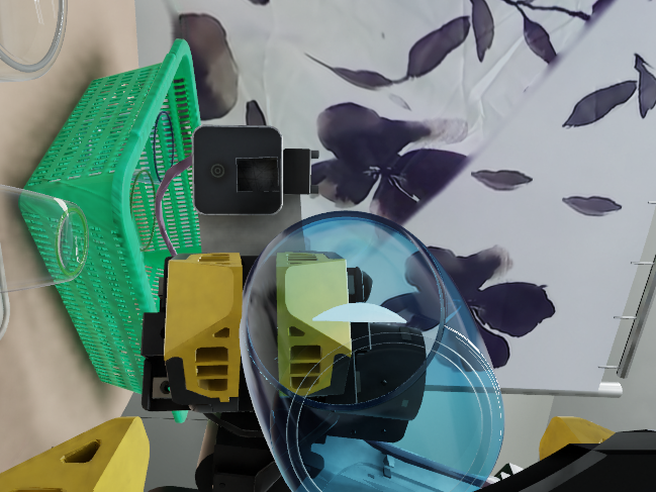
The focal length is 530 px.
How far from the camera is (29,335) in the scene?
439 mm

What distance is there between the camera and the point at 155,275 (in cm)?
72.8

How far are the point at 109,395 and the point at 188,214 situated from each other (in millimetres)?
247

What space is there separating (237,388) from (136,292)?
259mm

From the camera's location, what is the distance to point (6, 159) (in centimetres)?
39.3

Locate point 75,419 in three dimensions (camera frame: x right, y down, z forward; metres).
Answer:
(-0.261, 0.180, 0.538)

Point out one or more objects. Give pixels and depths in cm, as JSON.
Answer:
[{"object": "clear cup", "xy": [31, 247], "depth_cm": 29.0}, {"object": "transparent cup", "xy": [373, 361], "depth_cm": 10.7}, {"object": "green basket", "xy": [100, 313], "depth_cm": 48.9}]

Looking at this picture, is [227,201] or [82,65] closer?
[227,201]

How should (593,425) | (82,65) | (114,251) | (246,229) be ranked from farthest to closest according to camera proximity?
(82,65)
(114,251)
(246,229)
(593,425)

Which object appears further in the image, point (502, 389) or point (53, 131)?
point (502, 389)

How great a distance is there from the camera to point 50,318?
474mm

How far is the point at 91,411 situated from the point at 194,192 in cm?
45.0

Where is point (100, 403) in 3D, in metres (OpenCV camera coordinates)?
(-0.265, 0.183, 0.606)

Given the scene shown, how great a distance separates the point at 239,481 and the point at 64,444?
0.24 meters

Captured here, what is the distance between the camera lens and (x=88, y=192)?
0.39 meters

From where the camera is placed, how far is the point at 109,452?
0.10 m

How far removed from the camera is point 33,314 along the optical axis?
1.458ft

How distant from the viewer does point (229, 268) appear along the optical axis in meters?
0.16
